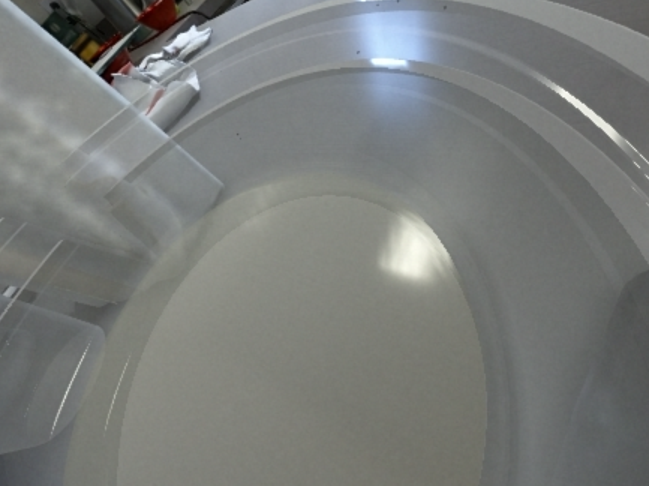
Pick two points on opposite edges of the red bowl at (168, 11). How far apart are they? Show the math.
Physical size ≈ 13.3 cm
Edge pixels: (145, 26), (175, 2)
Size in the image = √((175 - 145)² + (26 - 2)²) = 38 px
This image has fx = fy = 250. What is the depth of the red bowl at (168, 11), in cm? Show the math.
Distance from the camera = focal length · physical size / size in the image = 250 · 13.3 / 38 = 87.5 cm
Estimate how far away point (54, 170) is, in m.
0.135
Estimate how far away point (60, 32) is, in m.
0.956
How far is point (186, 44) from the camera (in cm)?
51.3
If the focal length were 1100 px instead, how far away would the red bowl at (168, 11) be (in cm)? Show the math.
Distance from the camera = focal length · physical size / size in the image = 1100 · 13.3 / 38 = 385.0 cm
